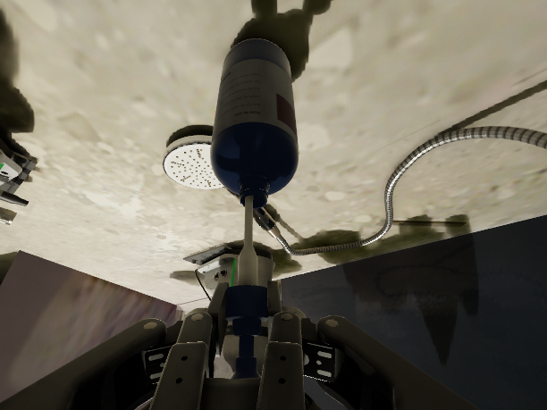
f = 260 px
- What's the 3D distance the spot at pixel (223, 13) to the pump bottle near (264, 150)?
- ~5.7 inches
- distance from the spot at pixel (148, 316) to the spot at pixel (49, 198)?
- ~32.4 inches
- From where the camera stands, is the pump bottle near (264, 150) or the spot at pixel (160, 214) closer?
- the pump bottle near (264, 150)
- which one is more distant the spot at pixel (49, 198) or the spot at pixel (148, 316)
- the spot at pixel (148, 316)
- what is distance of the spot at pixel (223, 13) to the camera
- ~8.9 inches
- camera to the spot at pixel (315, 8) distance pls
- ~9.0 inches
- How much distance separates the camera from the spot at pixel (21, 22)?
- ~8.8 inches
